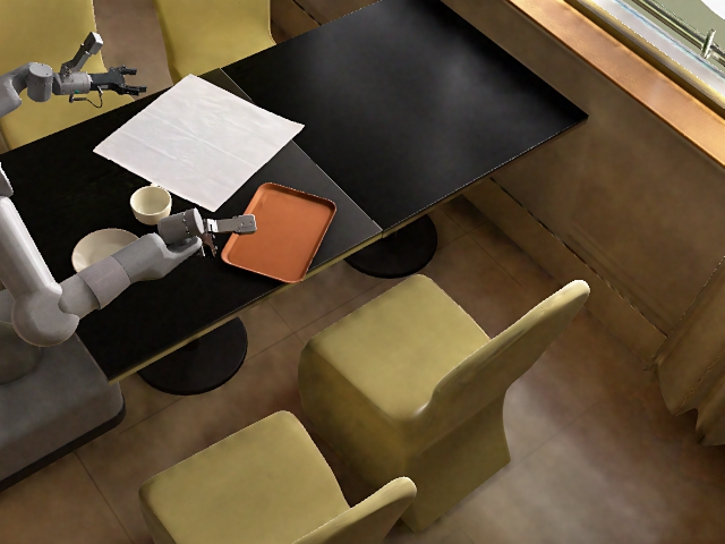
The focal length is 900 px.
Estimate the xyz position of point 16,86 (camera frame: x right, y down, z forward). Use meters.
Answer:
(-0.879, -0.470, 2.282)

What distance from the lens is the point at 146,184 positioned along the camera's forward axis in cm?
242.0

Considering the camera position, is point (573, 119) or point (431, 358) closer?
point (431, 358)

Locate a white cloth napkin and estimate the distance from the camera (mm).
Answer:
[193,138], 2541 mm

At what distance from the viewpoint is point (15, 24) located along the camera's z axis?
9.068 ft

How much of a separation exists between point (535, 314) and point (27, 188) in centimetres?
137.0

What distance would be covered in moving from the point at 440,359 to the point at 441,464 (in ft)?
1.040

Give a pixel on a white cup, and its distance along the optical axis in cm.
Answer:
(145, 198), 234.3 cm

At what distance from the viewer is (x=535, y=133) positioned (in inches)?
104.62

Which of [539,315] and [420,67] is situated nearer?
[539,315]

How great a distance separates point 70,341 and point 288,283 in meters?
0.723

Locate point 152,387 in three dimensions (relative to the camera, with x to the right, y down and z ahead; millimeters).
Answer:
(-657, 360, 2811)

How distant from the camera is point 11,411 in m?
2.396

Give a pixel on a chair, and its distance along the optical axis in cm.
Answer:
[409,363], 245.8 cm

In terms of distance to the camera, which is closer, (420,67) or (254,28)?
(420,67)

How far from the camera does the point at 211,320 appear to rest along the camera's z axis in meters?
2.159

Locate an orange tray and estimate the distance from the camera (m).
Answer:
(264,252), 2.301 m

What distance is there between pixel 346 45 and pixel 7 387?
143.7 centimetres

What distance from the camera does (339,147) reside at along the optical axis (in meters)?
2.570

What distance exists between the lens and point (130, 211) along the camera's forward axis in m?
2.355

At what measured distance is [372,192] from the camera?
8.107 ft
